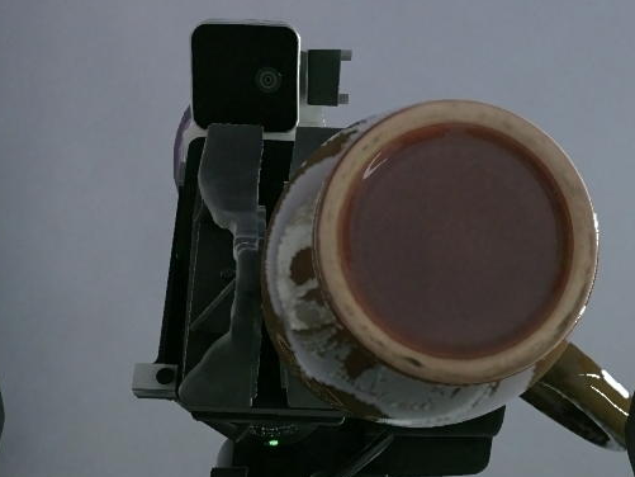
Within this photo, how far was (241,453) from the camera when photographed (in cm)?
35.3

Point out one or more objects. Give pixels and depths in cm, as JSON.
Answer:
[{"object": "brown mug", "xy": [442, 312], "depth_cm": 11.5}]

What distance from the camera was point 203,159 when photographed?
265mm

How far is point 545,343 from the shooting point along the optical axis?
0.371ft

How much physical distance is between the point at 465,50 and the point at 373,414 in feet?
1.930

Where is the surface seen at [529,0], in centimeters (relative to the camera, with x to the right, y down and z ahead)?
(18.1, -20.3, 67.9)

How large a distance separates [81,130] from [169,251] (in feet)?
0.425

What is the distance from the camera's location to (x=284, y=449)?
1.167 ft

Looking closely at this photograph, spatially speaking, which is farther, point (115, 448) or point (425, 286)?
point (115, 448)

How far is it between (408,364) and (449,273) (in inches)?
0.58

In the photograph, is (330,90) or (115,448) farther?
(115,448)

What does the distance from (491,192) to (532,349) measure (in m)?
0.024

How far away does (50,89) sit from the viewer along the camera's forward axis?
67.7 centimetres

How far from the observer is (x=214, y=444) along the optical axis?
736mm

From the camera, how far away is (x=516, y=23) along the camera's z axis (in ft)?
2.238

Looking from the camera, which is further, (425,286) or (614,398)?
(614,398)

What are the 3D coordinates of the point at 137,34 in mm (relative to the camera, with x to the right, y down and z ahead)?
(-153, -173, 672)

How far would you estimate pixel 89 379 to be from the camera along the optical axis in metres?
0.722
